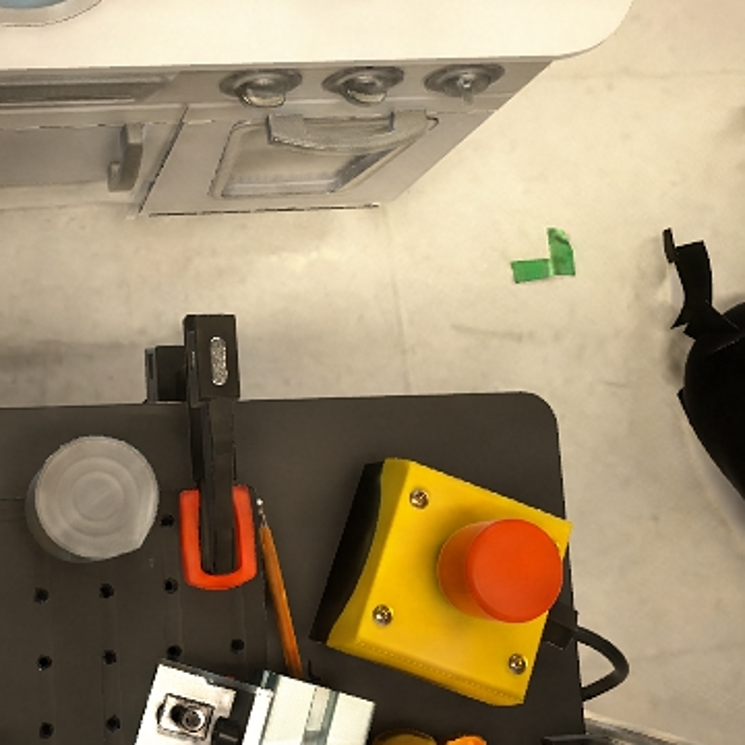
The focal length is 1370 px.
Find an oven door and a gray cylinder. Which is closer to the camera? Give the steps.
Oven door: at (251, 156), depth ~ 114.7 cm
Gray cylinder: at (67, 512), depth ~ 48.0 cm
Compare the depths: 48.0 < 114.7
Closer to the camera: gray cylinder
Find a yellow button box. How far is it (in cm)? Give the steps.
Pixel: (427, 553)
Edge pixels: (412, 676), (476, 486)
Apparent size = sqrt((476 - 412)**2 + (676 - 486)**2) = 200 px
Physical size ~ 7.8 cm
Depth = focal length * physical size / apparent size = 1370 * 7.8 / 200 = 53.4 cm
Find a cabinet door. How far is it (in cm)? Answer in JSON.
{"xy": [54, 156], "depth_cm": 106.2}
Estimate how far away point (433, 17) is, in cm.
93.1
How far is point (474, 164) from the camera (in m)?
1.412
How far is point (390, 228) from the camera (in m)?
1.378
